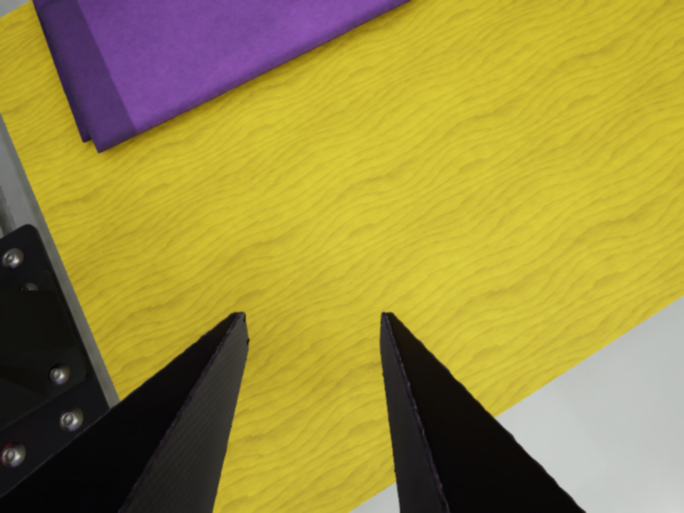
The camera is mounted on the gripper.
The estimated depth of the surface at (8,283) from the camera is 322 millimeters.
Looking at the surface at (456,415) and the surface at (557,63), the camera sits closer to the surface at (456,415).
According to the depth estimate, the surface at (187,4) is 282 millimeters from the camera.
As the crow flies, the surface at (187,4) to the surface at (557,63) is 211 millimeters.
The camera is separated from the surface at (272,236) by 243 millimeters.
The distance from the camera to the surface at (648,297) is 212 millimeters.
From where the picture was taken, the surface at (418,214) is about 237 millimeters away.
